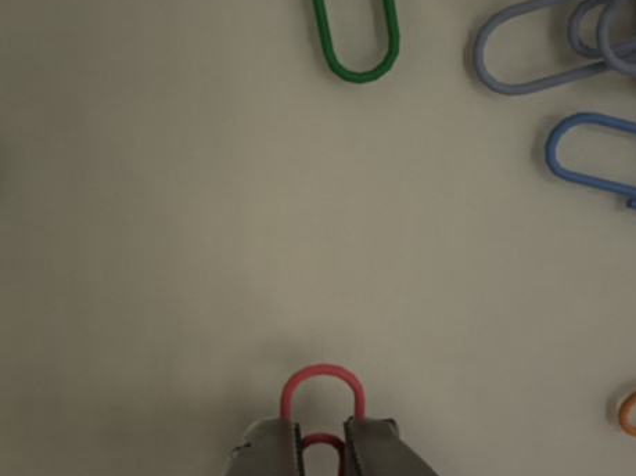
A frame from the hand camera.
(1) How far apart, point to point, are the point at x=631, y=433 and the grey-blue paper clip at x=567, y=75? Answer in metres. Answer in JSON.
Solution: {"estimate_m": 0.045}
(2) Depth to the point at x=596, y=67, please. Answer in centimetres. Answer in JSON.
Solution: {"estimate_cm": 7.1}
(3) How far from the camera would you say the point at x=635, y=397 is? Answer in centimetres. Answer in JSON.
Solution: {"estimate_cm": 8.9}
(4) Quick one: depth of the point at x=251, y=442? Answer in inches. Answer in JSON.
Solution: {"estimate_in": 2.7}
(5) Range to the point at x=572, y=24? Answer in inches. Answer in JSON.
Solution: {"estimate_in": 2.7}
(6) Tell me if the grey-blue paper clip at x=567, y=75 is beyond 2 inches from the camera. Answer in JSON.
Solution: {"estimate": true}
